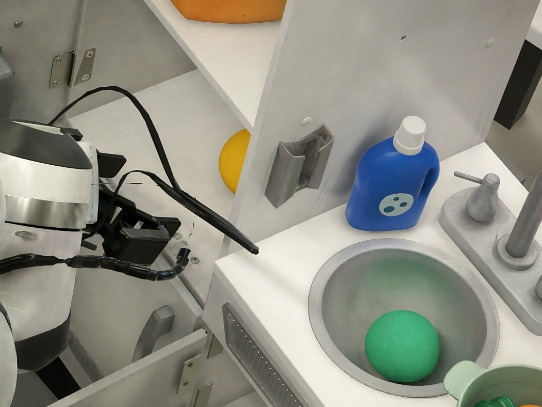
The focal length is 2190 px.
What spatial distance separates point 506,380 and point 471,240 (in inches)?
7.17

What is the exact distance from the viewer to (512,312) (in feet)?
6.168

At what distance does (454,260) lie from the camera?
1.901m

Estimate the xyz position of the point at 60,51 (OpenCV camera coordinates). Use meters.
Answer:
(-0.188, -0.135, 1.955)

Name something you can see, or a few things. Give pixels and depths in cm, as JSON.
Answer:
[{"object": "green ball", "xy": [413, 345], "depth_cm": 185.1}, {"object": "blue detergent bottle", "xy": [400, 200], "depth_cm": 187.1}, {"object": "tap spout", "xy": [520, 236], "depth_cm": 186.7}]

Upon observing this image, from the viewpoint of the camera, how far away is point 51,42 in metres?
1.935

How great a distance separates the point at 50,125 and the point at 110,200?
0.181 m

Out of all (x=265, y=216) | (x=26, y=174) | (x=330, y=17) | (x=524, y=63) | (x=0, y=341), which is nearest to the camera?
(x=0, y=341)

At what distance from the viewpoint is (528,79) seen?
10.262 feet

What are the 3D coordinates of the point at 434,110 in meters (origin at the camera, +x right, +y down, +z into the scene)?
(0.141, -0.080, 1.892)

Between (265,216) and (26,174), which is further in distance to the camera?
(265,216)

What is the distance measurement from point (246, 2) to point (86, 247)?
243 millimetres

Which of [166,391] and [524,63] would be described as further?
[524,63]

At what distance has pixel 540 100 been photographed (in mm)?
3264

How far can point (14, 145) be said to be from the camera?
1.560m

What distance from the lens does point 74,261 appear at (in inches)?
62.48

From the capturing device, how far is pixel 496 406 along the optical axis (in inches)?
68.18

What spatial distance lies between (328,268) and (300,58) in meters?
0.249
